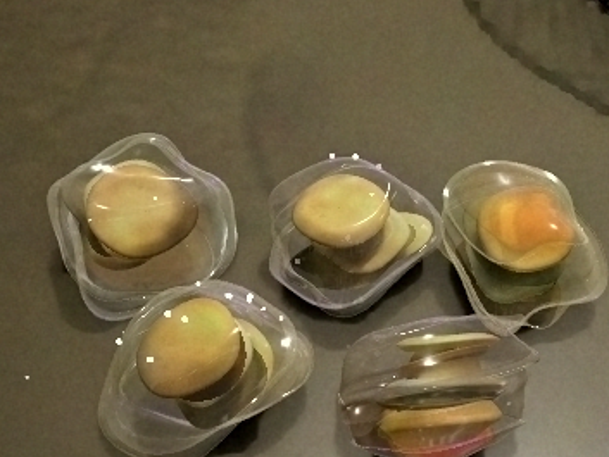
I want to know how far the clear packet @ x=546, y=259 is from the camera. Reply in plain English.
The camera is separated from the clear packet @ x=546, y=259 by 21.0 cm.
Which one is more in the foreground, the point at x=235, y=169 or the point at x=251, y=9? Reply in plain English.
In this photo, of the point at x=235, y=169 and the point at x=251, y=9, the one closer to the camera is the point at x=235, y=169.
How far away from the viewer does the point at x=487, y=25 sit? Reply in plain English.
The point at x=487, y=25 sits 30.9 cm from the camera.
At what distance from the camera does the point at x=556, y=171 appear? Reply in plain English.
As far as I can tell, the point at x=556, y=171 is 26.2 cm from the camera.
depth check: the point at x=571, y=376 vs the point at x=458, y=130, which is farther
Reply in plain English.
Of the point at x=571, y=376 and the point at x=458, y=130, the camera is farther from the point at x=458, y=130.
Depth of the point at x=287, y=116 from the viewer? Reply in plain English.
The point at x=287, y=116 sits 28.2 cm from the camera.
